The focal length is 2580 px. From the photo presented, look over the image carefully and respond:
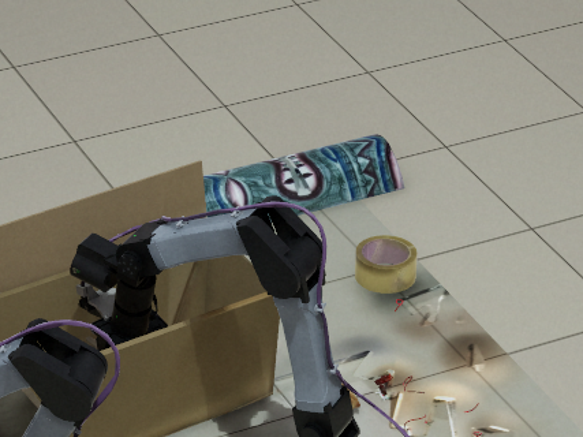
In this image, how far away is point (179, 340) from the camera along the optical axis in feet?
12.63

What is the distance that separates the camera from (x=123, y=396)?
384.6 centimetres

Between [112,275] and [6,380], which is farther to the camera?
[112,275]

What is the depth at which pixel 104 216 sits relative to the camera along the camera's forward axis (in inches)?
155.83

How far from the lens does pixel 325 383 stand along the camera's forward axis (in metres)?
3.74

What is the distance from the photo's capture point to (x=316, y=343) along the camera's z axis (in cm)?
370.5

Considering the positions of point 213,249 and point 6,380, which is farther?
point 213,249

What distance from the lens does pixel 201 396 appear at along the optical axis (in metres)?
3.95

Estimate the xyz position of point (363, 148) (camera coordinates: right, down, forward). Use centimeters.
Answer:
(12.8, -12.5, 456.4)

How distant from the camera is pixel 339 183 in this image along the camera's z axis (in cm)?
451.7

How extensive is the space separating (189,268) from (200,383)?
235mm

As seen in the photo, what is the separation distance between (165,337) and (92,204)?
0.838 feet

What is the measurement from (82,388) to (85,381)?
16 mm

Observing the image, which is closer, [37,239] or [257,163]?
[37,239]

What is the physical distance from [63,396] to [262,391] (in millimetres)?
656

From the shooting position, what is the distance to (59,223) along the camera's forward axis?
3.92m

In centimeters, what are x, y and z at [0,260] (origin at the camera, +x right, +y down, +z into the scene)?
(-43.8, 6.3, 388.0)

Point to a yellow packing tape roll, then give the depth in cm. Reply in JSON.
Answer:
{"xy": [404, 264], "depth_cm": 427.4}
